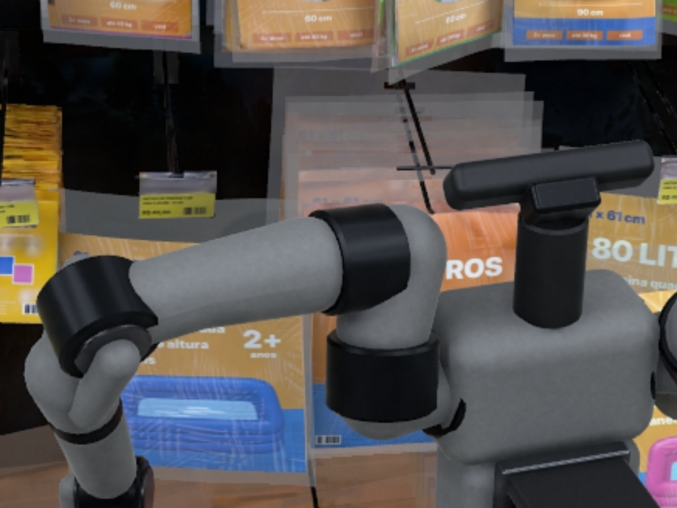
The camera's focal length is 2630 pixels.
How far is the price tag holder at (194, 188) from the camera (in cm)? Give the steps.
Actual size: about 7.7 cm
Edge pixels: (139, 196), (215, 194)
Size in the image = sqrt((215 - 139)^2 + (196 - 194)^2) = 76 px
Depth = focal length * actual size / size in the image = 2630 * 7.7 / 76 = 266.5 cm
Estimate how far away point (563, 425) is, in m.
2.267
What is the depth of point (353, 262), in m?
2.130
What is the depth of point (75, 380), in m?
2.116
